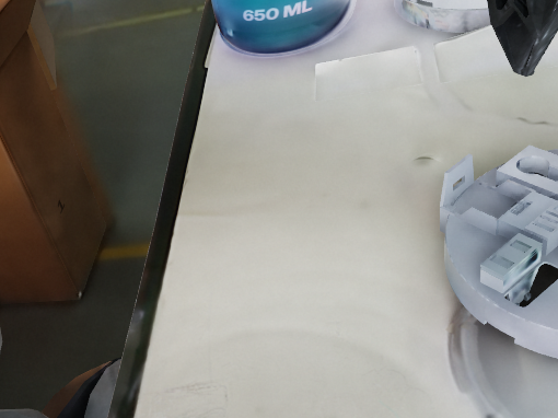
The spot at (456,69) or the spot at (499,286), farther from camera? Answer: The spot at (456,69)
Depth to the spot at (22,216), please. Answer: 132.7 cm
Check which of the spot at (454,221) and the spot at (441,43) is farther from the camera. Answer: The spot at (441,43)
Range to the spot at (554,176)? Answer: 30.4 cm
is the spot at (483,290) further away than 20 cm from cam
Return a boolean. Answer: True
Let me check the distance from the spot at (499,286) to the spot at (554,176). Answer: 6.6 cm
